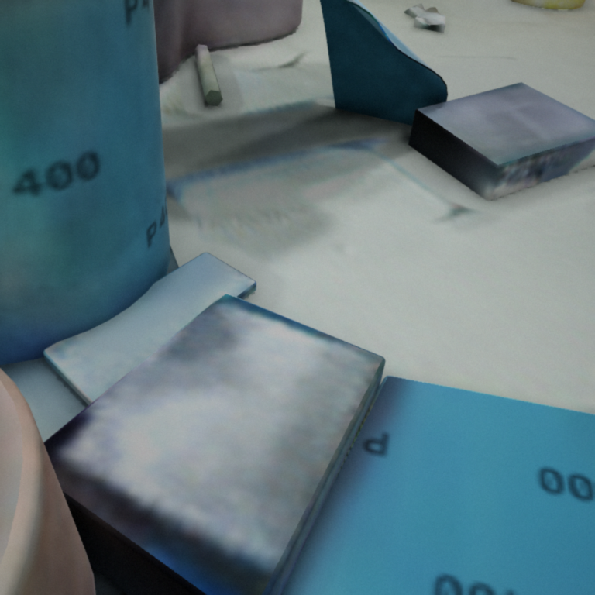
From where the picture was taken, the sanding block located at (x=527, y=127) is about 38 centimetres away.
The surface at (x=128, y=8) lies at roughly 20 centimetres from the camera.
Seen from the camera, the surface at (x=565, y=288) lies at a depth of 30 centimetres.
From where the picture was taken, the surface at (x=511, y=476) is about 20 centimetres away.
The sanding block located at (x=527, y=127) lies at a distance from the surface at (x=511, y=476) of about 25 centimetres.
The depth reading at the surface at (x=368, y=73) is 41 centimetres.
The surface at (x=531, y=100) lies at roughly 41 centimetres from the camera.
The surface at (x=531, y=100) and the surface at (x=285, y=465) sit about 33 centimetres from each other.
